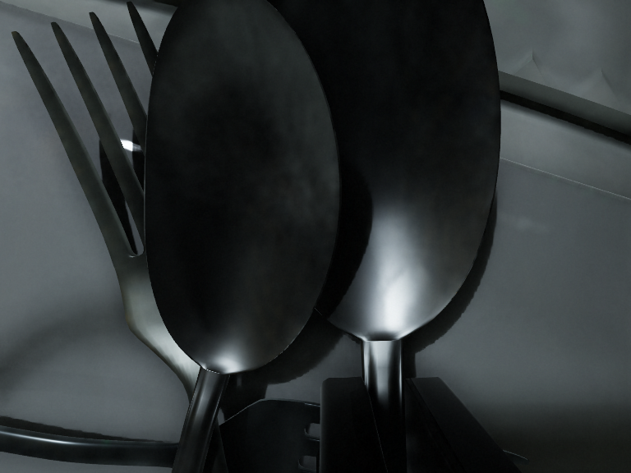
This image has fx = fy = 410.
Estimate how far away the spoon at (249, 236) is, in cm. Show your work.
True span ~ 3.4 cm
Opposite edges: (144, 236), (338, 236)
Apparent span = 338 - 144 = 194 px
Distance from the camera = focal length * true span / apparent span = 410 * 3.4 / 194 = 7.2 cm
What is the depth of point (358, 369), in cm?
8.8
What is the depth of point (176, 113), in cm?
6.5
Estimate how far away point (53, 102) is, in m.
0.074
